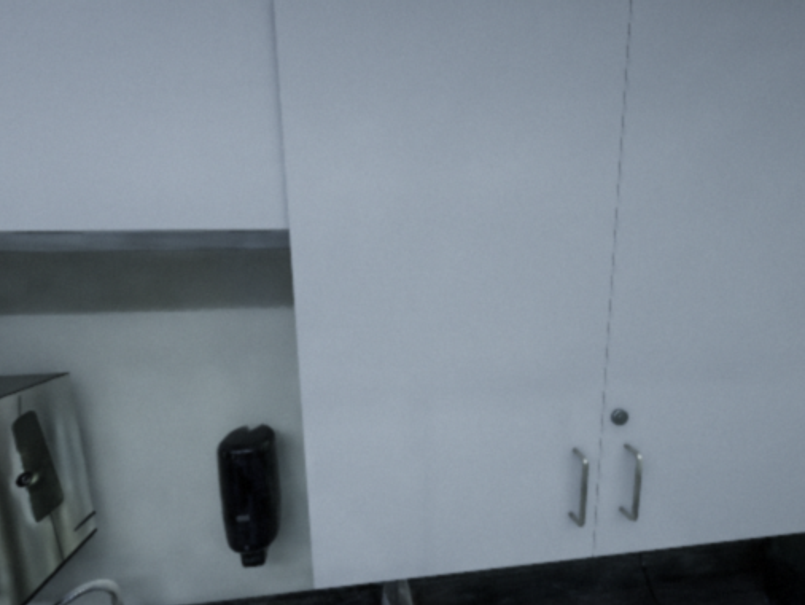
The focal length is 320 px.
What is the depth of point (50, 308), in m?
0.670
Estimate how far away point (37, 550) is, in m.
0.603
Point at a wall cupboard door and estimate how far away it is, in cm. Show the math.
Location: (478, 121)
Endpoints: (294, 294), (610, 294)
Apparent span = 610 - 294 = 316 px
True span ≈ 41.3 cm
Distance from the camera = focal length * true span / apparent span = 320 * 41.3 / 316 = 41.8 cm
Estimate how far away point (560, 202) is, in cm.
41.3
